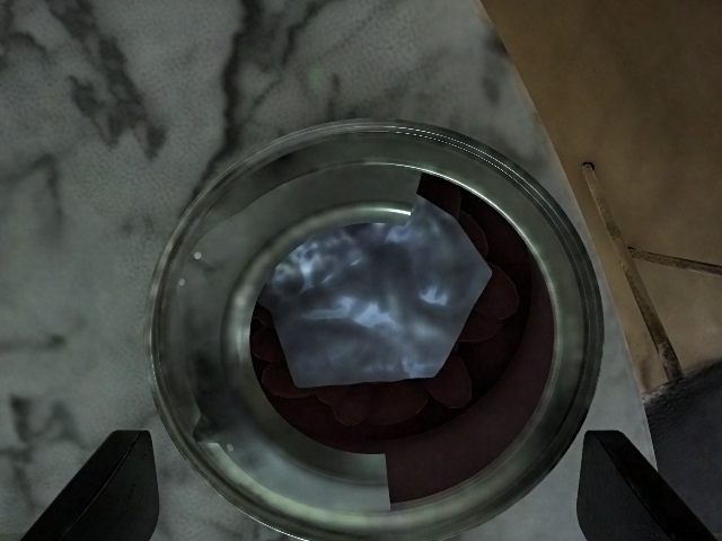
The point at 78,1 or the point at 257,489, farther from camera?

the point at 78,1

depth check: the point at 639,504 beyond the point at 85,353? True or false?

false

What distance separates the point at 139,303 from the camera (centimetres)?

16.3cm

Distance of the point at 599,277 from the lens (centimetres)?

16.2cm

